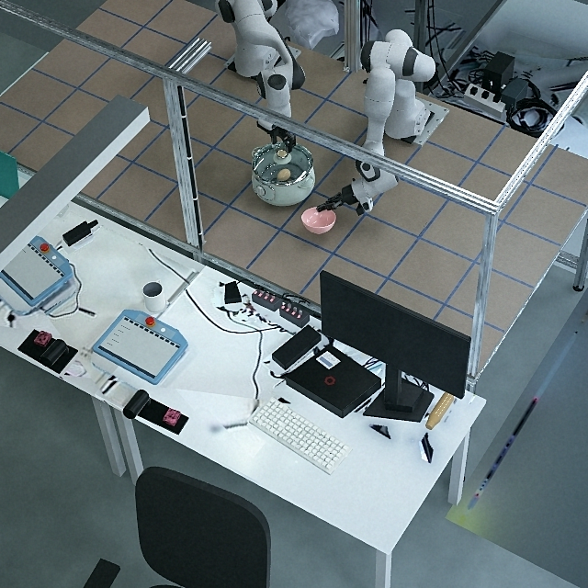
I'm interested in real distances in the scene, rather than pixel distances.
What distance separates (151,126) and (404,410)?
173.5cm

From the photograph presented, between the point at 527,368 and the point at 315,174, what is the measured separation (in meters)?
1.241

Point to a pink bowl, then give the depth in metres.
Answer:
(309, 218), 4.881 metres

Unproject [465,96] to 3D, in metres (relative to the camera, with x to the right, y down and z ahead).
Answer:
(0.870, -1.005, 6.397)

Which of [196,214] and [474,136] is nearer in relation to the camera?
[196,214]

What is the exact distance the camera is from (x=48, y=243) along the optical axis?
4954 mm

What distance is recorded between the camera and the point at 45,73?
5545mm

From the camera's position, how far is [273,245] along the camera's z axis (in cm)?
486.3

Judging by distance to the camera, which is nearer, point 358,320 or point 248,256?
point 358,320

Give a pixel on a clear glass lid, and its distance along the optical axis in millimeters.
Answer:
[272,157], 4935 millimeters

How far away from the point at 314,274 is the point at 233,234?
37.7 centimetres

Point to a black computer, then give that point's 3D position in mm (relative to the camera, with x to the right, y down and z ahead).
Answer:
(339, 375), at (162, 290, 4497)

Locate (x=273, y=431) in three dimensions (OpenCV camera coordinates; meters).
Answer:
(-0.072, 0.479, 4.393)

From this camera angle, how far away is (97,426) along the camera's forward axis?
17.246 ft

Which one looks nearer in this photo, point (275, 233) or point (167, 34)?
point (275, 233)

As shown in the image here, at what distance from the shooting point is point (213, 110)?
210.91 inches

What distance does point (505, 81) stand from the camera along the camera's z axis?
6.412m

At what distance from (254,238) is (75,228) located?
73.1 centimetres

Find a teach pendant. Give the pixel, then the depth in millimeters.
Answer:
(152, 346), 4628 millimeters

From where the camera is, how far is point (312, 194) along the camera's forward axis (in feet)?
16.496

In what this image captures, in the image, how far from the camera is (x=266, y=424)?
174.13 inches

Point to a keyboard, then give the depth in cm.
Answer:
(299, 441), 436.7 cm
